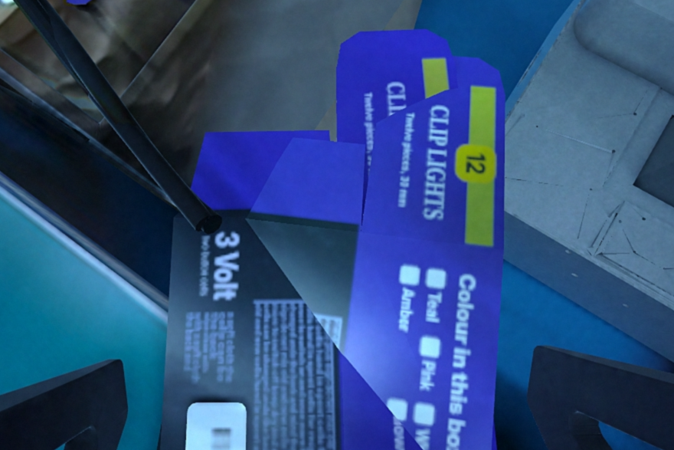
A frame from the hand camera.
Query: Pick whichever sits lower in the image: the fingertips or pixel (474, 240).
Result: the fingertips
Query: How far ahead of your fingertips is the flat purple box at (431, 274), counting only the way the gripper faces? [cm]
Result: 1.5
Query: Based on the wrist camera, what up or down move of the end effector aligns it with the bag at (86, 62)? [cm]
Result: up 6.6
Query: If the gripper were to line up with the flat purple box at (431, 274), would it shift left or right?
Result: right
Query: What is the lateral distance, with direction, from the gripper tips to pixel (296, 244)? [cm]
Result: left 0.7
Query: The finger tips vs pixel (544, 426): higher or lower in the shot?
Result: higher
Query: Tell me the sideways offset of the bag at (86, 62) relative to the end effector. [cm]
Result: left 4.7
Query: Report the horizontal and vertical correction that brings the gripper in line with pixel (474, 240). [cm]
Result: right 3.6; up 2.6
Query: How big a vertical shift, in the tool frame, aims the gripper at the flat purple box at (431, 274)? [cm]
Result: up 1.9
